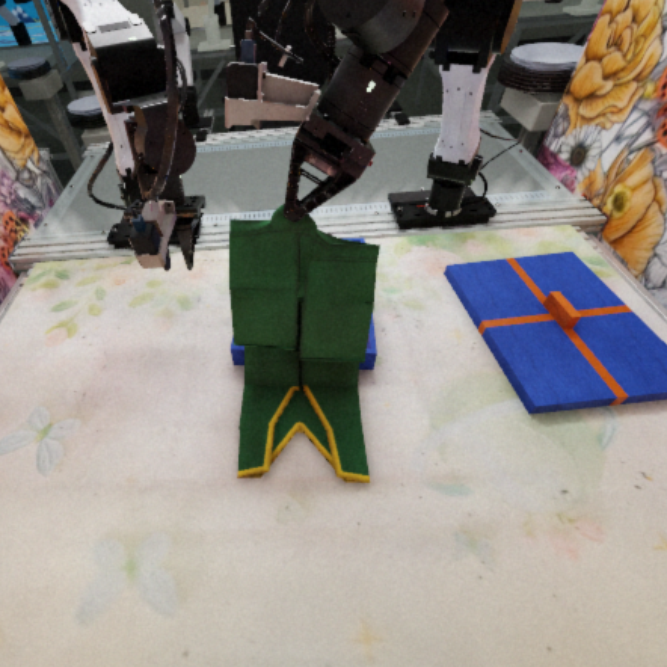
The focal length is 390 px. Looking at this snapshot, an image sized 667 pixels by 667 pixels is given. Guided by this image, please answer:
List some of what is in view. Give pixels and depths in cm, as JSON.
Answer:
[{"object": "lid", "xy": [528, 332], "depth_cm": 64.7}, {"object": "sleeveless shirt", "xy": [301, 332], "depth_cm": 46.5}]

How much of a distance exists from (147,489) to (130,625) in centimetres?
13.9

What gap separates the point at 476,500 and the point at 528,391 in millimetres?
171

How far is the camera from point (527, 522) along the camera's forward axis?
0.472m

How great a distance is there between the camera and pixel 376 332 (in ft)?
2.142

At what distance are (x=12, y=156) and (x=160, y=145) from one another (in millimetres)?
685

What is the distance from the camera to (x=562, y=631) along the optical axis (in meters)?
0.406

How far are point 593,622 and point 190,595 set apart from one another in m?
0.393

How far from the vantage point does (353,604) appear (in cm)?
39.3

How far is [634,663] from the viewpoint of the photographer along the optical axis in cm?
39.8

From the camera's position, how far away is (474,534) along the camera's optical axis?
455 millimetres

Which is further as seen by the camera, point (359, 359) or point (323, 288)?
point (359, 359)

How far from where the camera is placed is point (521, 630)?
401mm

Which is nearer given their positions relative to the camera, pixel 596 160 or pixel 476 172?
pixel 476 172

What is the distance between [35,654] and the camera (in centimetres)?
32.0

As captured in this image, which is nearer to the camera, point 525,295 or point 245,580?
point 245,580

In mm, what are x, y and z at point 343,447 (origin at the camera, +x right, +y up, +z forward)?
(-2, -148, 499)

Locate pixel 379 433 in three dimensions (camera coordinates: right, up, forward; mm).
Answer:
(44, -136, 528)
